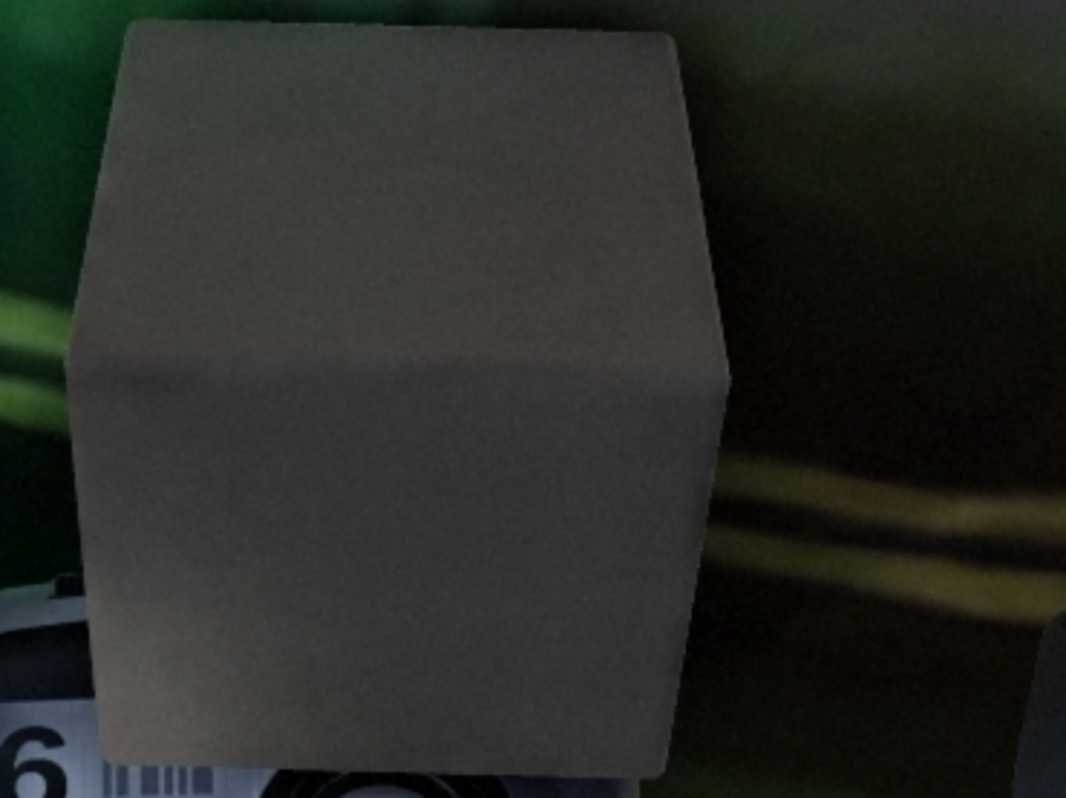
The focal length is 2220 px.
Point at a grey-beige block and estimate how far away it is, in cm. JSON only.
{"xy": [321, 243], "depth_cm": 9.5}
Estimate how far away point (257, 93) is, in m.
0.104
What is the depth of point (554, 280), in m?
0.094
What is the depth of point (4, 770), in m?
0.115
